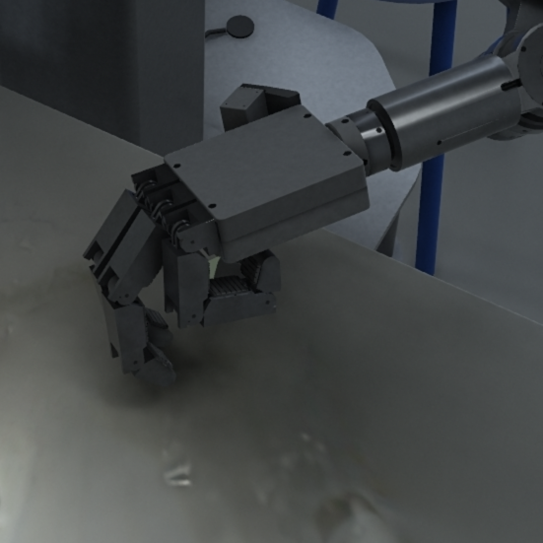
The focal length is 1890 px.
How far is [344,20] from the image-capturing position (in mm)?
2439

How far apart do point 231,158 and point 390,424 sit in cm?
21.0

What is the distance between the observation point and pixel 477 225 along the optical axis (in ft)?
7.437

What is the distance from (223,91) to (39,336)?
0.603 metres

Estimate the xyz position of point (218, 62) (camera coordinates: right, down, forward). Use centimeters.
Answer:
(-5.2, -20.5, 185.9)

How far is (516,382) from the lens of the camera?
1.283 metres

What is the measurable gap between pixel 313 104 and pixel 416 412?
0.624m

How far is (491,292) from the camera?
7.264ft

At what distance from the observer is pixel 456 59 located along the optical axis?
240.9 centimetres

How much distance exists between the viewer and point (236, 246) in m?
1.168

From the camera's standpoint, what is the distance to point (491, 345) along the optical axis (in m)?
1.299

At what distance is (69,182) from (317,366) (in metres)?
0.233

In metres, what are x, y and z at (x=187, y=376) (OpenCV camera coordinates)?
(-0.057, 0.071, 1.275)

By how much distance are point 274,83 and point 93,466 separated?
0.698 m

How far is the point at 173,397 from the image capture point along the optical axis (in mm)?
1265

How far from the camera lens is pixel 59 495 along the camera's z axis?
1221mm

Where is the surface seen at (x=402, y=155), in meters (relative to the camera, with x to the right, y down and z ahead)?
(0.084, -0.074, 1.217)
